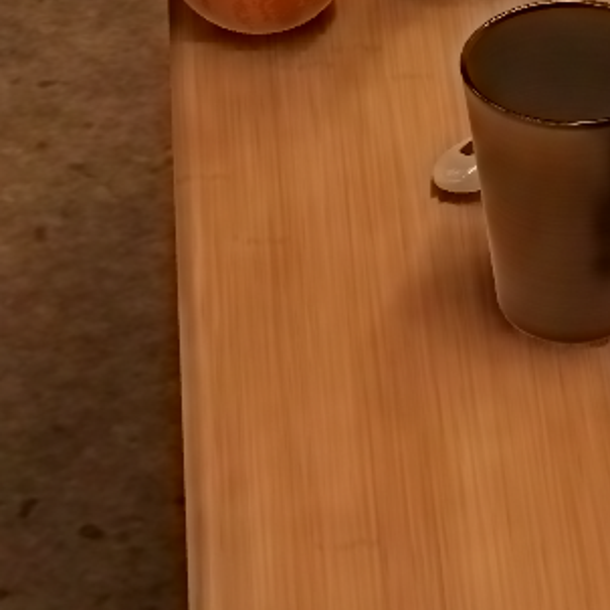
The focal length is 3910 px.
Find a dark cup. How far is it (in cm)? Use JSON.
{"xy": [556, 192], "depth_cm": 127.5}
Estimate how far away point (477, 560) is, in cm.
123.4
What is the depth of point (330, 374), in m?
1.308
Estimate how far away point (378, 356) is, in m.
1.316
